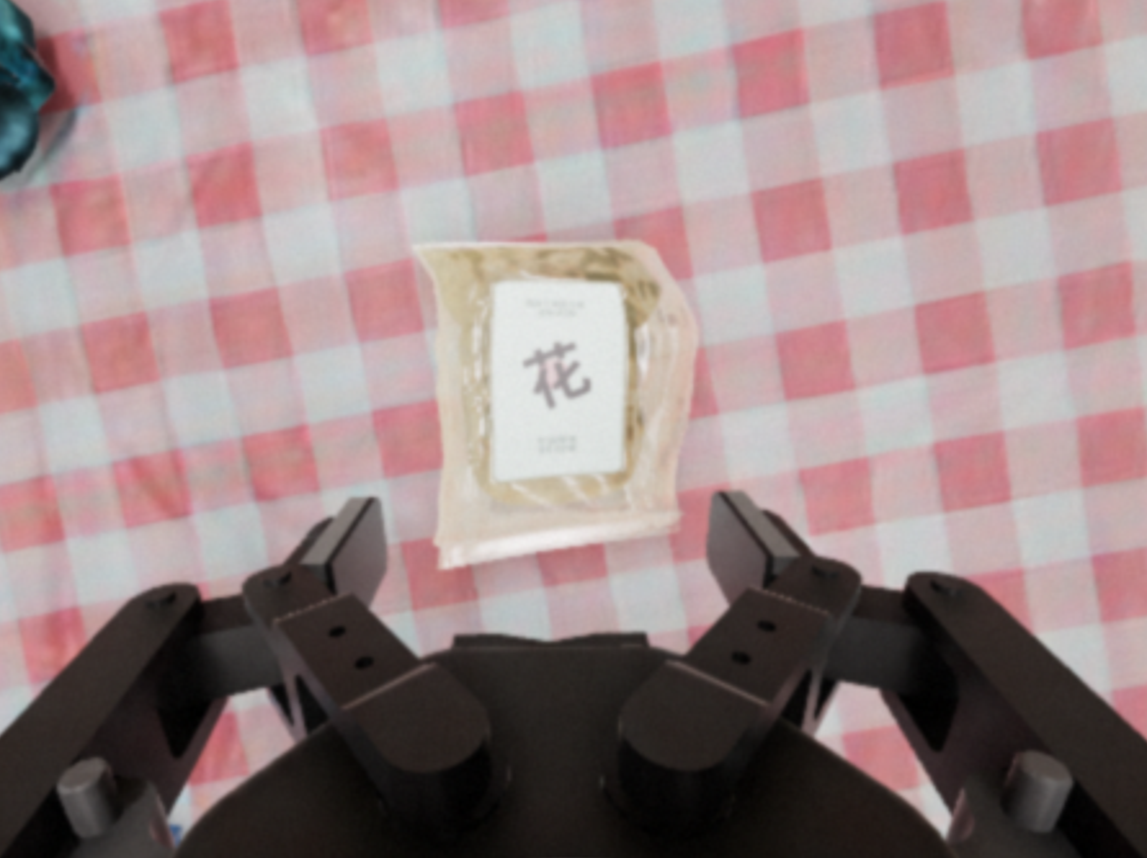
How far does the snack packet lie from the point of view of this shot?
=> The snack packet sits 20.1 cm from the camera.
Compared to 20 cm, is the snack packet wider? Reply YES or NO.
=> NO
